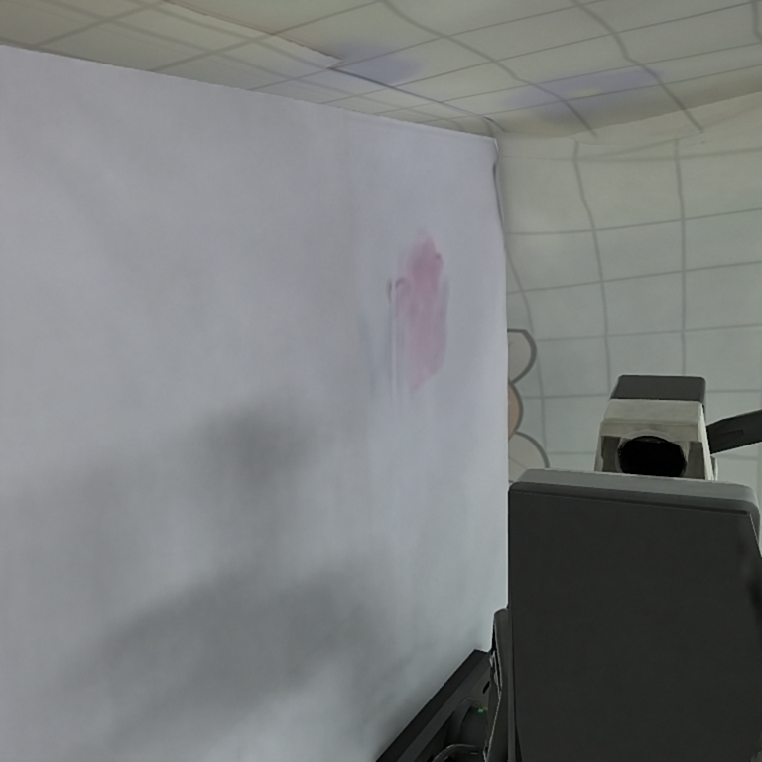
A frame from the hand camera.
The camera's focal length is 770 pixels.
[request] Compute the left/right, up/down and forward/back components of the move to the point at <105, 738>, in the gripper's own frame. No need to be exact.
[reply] left by 12 cm / down by 19 cm / forward by 16 cm
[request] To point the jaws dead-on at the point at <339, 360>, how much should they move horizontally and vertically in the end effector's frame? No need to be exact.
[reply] left by 3 cm / down by 10 cm
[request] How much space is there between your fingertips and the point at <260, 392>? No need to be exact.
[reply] 31 cm
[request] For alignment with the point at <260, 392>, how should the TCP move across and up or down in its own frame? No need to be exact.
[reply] left by 7 cm / down by 9 cm
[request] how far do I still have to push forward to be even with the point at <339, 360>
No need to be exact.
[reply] 35 cm
